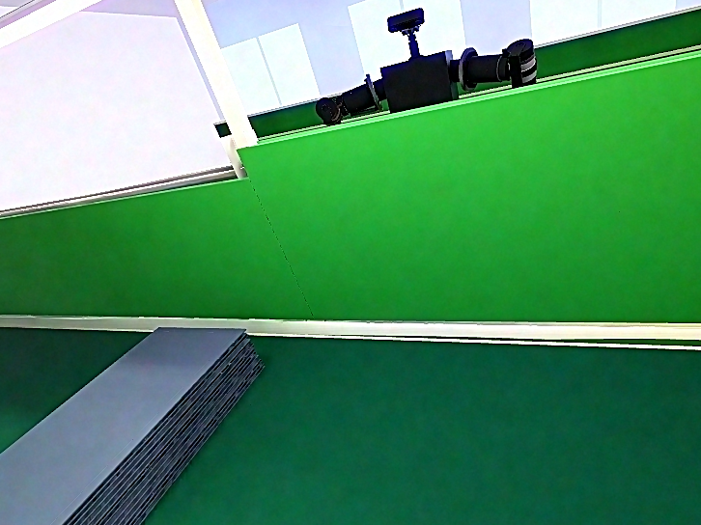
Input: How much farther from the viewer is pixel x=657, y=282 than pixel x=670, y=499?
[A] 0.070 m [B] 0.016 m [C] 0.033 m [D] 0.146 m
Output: D
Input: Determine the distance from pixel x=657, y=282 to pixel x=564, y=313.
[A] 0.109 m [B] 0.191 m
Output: B
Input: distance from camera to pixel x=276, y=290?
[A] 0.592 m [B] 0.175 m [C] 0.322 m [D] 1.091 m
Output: D
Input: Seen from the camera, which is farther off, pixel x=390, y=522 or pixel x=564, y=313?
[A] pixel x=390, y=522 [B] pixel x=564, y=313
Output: B
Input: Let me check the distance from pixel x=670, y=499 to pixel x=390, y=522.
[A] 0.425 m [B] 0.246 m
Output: A
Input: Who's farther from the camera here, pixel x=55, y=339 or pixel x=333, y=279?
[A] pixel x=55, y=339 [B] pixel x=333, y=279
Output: A
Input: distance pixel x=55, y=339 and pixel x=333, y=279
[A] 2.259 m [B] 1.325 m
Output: B
